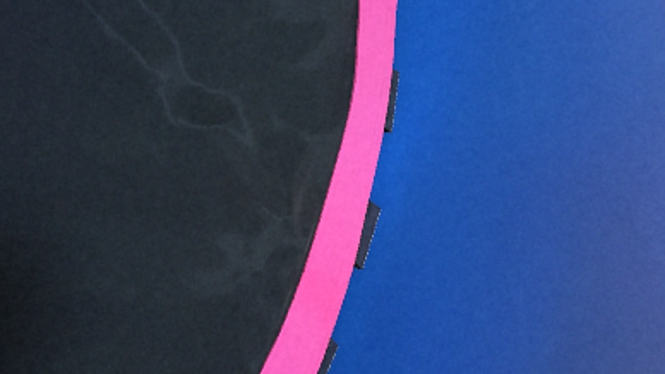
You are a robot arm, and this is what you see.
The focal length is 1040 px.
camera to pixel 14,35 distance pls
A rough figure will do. Around 0.37 m
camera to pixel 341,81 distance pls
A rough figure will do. Around 0.54 m
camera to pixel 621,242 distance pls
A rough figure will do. Around 0.93 m
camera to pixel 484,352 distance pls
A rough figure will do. Around 0.71 m
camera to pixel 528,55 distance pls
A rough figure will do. Around 0.76 m
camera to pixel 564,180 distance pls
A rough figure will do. Around 0.82 m
